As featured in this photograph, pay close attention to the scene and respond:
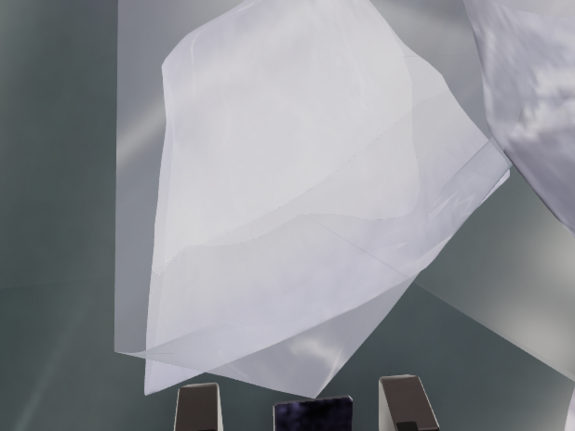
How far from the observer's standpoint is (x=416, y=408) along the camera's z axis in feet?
0.547

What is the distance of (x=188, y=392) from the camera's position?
17.1 cm

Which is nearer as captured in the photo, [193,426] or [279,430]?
[193,426]

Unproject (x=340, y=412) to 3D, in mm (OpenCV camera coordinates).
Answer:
(12, 44, 185)

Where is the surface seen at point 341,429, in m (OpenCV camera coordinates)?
(0.012, 0.047, 0.186)

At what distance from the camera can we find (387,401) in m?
0.170

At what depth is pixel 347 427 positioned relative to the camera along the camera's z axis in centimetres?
18.6

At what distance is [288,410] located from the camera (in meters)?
0.182

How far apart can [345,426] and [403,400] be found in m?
0.022

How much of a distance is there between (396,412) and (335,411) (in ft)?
0.072

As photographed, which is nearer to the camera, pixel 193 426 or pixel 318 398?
pixel 193 426

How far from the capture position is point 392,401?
0.169 m

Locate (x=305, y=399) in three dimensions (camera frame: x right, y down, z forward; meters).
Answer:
(0.004, 0.041, 0.184)

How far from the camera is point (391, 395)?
17.1cm

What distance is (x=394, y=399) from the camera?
16.9 cm

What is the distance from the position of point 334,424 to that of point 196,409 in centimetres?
3.5

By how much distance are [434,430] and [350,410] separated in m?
0.028

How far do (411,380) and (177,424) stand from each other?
4.9 centimetres

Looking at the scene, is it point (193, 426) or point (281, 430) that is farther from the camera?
point (281, 430)

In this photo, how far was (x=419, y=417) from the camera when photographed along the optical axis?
16.4 cm
